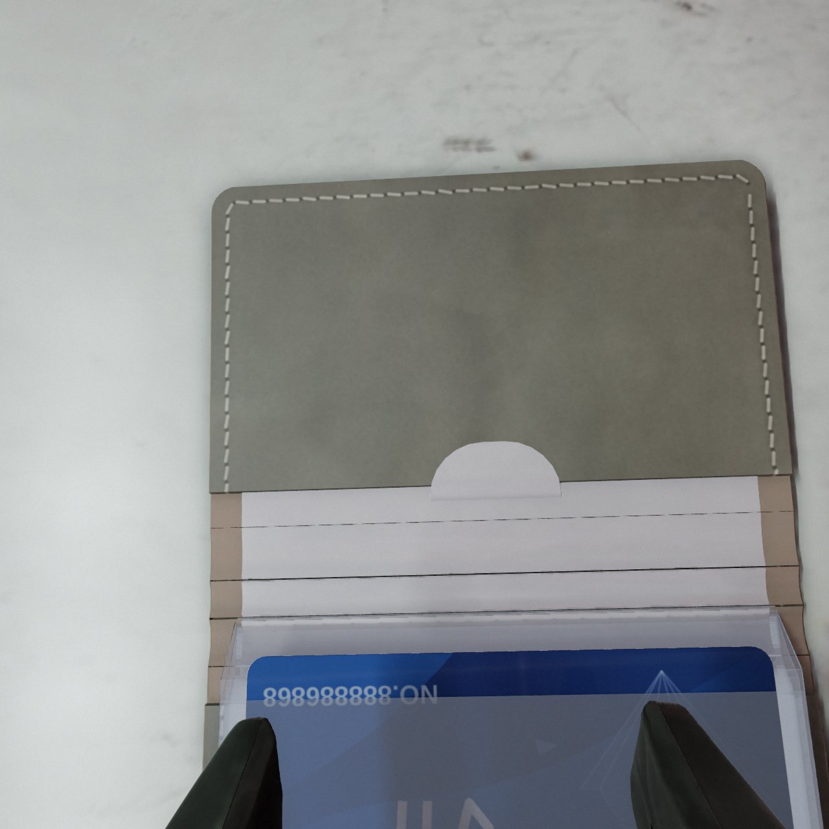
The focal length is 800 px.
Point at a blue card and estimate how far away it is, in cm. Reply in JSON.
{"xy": [375, 669], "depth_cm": 13.2}
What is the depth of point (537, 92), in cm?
16.5
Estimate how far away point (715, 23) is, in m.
0.166
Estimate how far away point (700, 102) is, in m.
0.162
